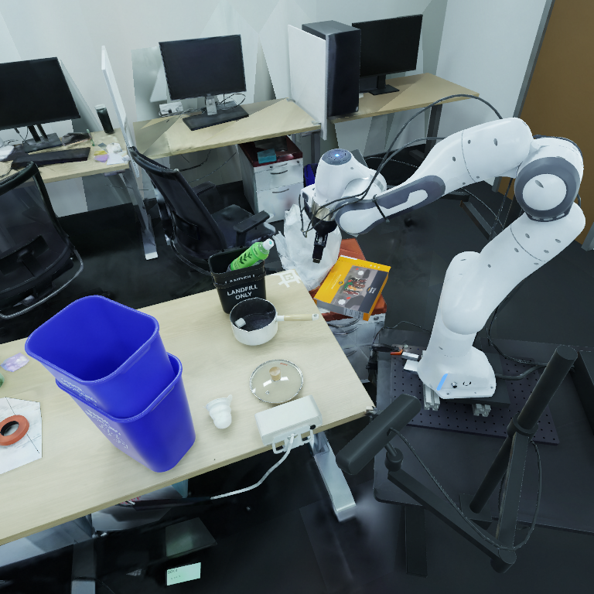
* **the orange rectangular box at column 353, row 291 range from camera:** 184 cm
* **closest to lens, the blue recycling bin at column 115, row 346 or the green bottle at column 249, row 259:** The blue recycling bin
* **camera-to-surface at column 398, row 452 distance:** 67 cm
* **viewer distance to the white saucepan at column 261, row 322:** 152 cm
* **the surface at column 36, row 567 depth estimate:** 162 cm
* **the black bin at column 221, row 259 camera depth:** 151 cm
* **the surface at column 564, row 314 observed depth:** 250 cm
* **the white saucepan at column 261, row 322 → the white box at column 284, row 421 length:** 46 cm
